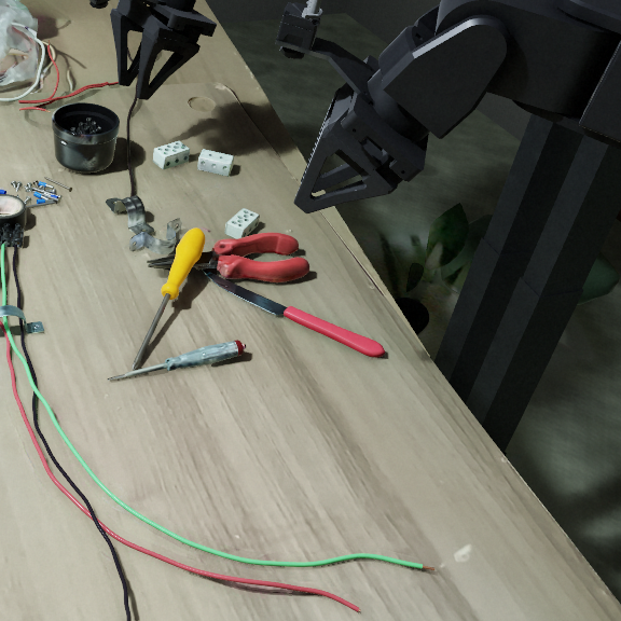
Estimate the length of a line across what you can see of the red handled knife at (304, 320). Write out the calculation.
True size ≈ 17.6 cm
Edge pixels: (214, 283), (384, 353)
Apparent size = √((384 - 214)² + (353 - 283)²) = 184 px
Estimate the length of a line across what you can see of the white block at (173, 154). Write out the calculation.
True size ≈ 4.4 cm
Edge pixels: (153, 161), (189, 149)
Apparent size = √((189 - 153)² + (161 - 149)²) = 38 px
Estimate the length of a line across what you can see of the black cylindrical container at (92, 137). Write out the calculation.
True size ≈ 6.7 cm
Edge pixels: (54, 137), (116, 137)
Apparent size = 116 - 54 = 62 px
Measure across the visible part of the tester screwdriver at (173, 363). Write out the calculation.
True size ≈ 12.5 cm
Edge pixels: (107, 380), (245, 345)
Apparent size = √((245 - 107)² + (380 - 345)²) = 142 px
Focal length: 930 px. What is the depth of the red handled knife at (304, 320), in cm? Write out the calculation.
Depth = focal length × true size / apparent size = 930 × 17.6 / 184 = 89.0 cm
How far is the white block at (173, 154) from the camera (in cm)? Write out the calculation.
Depth = focal length × true size / apparent size = 930 × 4.4 / 38 = 107.7 cm
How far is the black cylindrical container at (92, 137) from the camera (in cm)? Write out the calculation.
Depth = focal length × true size / apparent size = 930 × 6.7 / 62 = 100.5 cm
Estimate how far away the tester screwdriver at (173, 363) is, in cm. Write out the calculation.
Depth = focal length × true size / apparent size = 930 × 12.5 / 142 = 81.9 cm
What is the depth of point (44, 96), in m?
1.142
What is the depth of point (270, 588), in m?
0.637
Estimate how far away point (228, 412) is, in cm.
77.0
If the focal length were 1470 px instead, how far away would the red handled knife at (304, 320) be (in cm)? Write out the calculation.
Depth = focal length × true size / apparent size = 1470 × 17.6 / 184 = 140.6 cm
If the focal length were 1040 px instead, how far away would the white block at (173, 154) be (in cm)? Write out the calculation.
Depth = focal length × true size / apparent size = 1040 × 4.4 / 38 = 120.4 cm
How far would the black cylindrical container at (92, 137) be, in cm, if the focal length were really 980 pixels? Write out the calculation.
Depth = focal length × true size / apparent size = 980 × 6.7 / 62 = 105.9 cm
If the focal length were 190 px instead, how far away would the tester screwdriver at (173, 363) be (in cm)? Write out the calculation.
Depth = focal length × true size / apparent size = 190 × 12.5 / 142 = 16.7 cm
